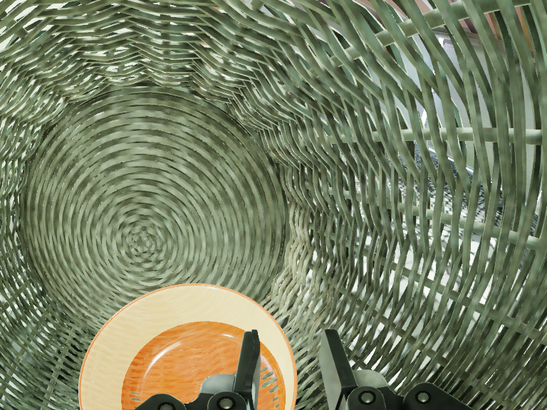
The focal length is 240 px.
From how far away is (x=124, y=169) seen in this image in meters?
0.11

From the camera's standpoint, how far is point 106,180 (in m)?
0.11

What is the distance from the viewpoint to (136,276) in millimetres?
128

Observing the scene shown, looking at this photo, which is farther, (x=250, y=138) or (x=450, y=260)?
(x=450, y=260)

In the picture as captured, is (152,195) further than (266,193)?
No

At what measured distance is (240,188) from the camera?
0.447ft

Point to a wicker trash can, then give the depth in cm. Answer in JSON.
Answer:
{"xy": [126, 218], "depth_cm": 12.0}

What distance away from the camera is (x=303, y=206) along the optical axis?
0.446ft

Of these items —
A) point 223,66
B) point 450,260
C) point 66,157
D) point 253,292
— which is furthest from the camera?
point 450,260

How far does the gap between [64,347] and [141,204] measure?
11.8cm

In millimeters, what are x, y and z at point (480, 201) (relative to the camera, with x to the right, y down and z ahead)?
(557, -11, 480)

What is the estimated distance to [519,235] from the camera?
0.04 metres

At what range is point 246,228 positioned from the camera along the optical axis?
145 mm

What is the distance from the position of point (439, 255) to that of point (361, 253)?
0.124 feet

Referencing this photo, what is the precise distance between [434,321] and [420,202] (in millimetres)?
47

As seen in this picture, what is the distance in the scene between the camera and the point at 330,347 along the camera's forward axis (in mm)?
83

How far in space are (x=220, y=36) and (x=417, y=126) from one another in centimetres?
6.5

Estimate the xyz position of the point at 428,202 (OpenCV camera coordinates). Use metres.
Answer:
(0.050, -0.001, 0.067)
